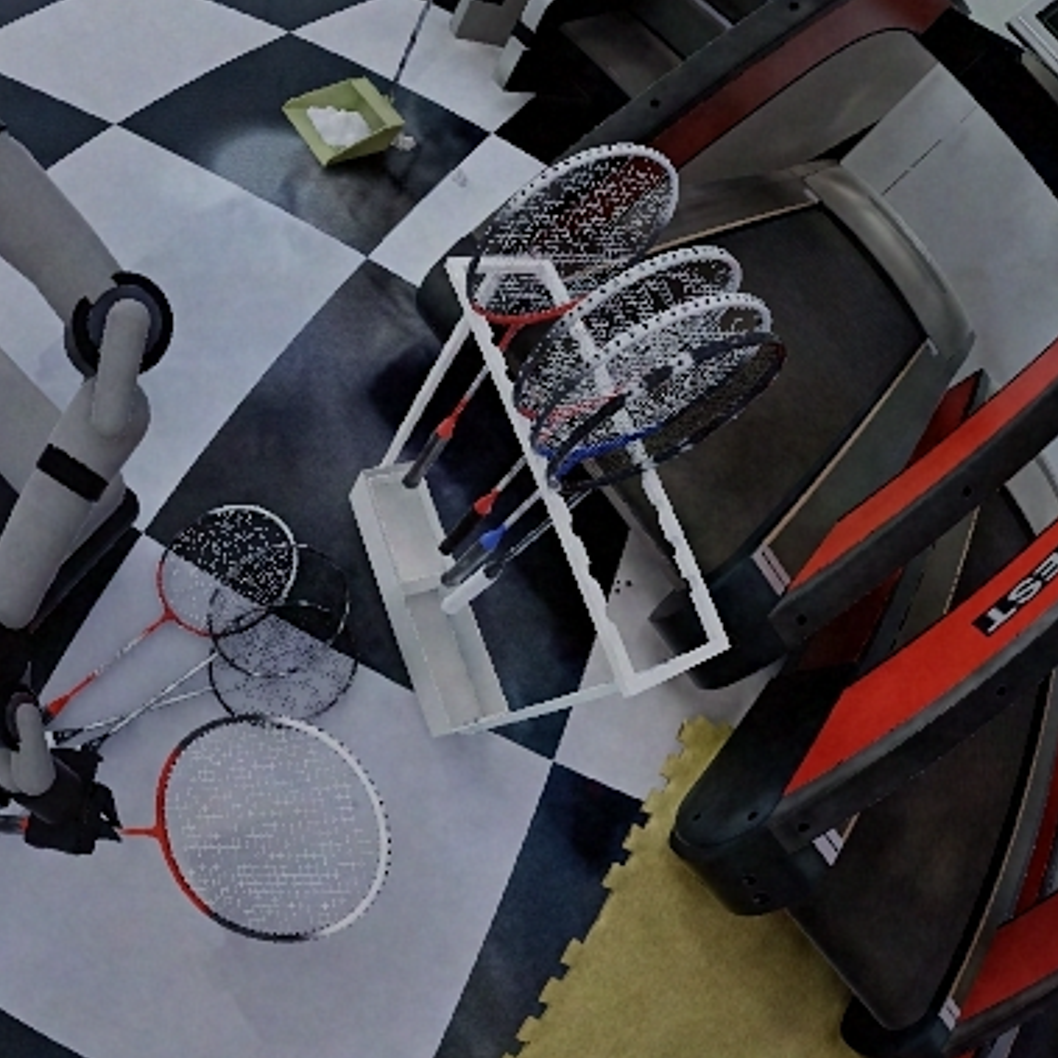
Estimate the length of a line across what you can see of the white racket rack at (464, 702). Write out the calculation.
True span ≈ 47.2 cm
Edges: (444, 348), (585, 703)
Span in the image = sqrt((585 - 444)^2 + (703 - 348)^2) = 382 px
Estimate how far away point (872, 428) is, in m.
1.384
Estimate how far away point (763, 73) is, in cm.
97.2
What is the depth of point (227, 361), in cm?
113.3
